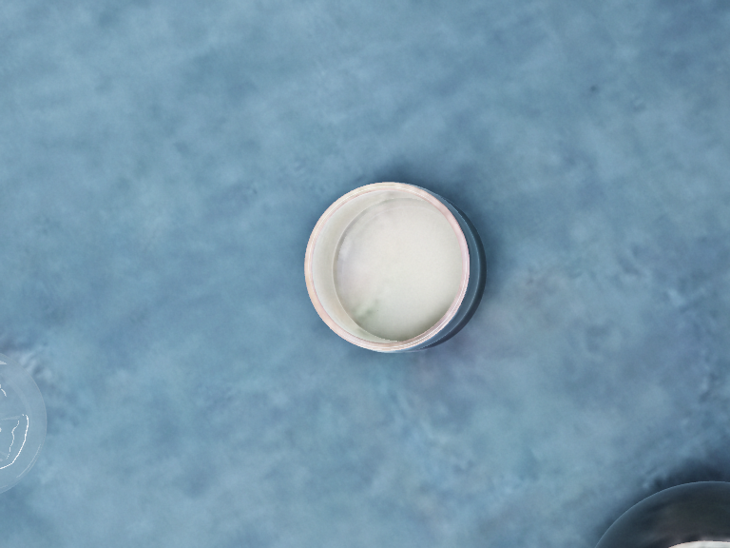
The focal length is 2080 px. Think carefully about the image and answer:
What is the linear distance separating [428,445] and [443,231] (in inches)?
2.94

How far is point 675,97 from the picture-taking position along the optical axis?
27.97 inches

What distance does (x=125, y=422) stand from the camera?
2.451ft

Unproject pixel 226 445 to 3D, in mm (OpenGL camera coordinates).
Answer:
(-49, -61, -739)

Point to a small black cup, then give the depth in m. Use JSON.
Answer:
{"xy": [412, 248], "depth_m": 0.723}

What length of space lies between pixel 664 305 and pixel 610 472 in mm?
60

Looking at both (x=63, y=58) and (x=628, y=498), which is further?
(x=63, y=58)

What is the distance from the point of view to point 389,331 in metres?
0.72

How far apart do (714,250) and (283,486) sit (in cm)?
17.2

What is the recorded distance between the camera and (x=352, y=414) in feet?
2.39

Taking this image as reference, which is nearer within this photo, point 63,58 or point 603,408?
point 603,408

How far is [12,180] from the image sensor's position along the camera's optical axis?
0.76 meters

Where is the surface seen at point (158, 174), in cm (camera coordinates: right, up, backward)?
(-7.5, 3.6, -74.8)

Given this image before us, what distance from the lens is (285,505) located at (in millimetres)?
733

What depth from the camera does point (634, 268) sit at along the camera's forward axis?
0.71m

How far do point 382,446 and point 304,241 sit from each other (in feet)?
0.26

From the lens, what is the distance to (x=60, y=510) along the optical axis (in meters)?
0.75
